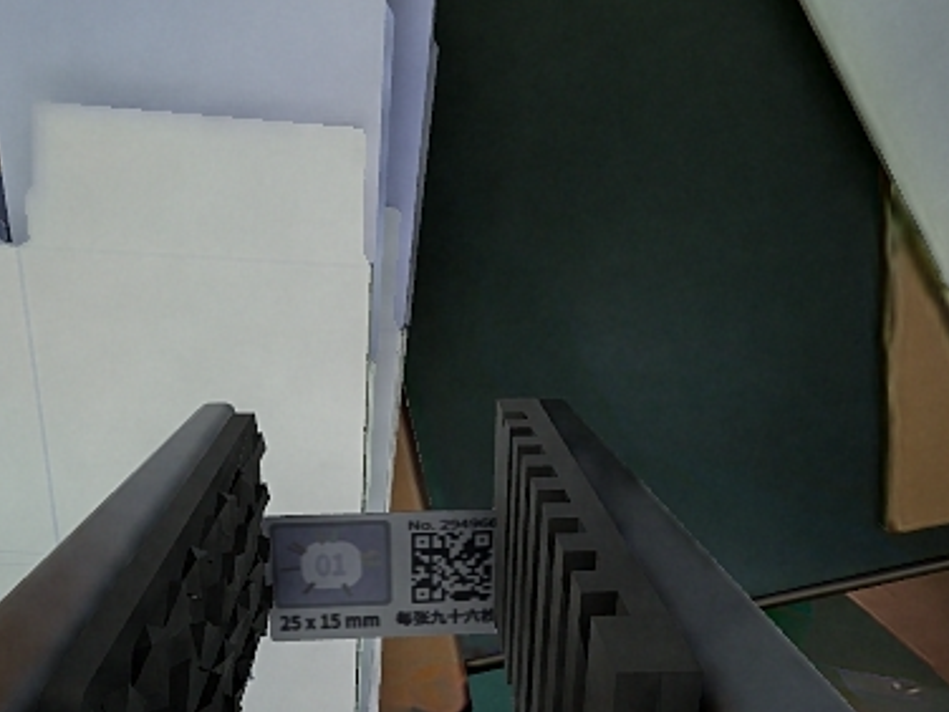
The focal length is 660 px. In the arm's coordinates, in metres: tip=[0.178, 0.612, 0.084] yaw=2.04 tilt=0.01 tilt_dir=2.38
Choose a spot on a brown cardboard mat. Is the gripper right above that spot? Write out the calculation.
Brown cardboard mat: at (942, 395)
Spot straight below the gripper: (389, 359)
Gap right in the image: about 0.135 m
Gap up in the image: about -0.018 m
Image right, in the arm's axes = (cos(yaw), sin(yaw)) = (cos(2.04), sin(2.04)) = (-0.452, 0.892)
Image up, in the arm's axes = (-sin(yaw), cos(yaw)) = (-0.892, -0.452)
Move = gap right * image right + gap up * image up = 0.135 * (-0.452, 0.892) + (-0.018) * (-0.892, -0.452) = (-0.045, 0.129) m
Target = tip + move = (0.178, 0.612) + (-0.045, 0.129) = (0.133, 0.741) m
Length of the move = sqrt((-0.045)^2 + 0.129^2) = 0.137 m
Lined up (within 0.02 m)? 0.137 >= 0.02, so no
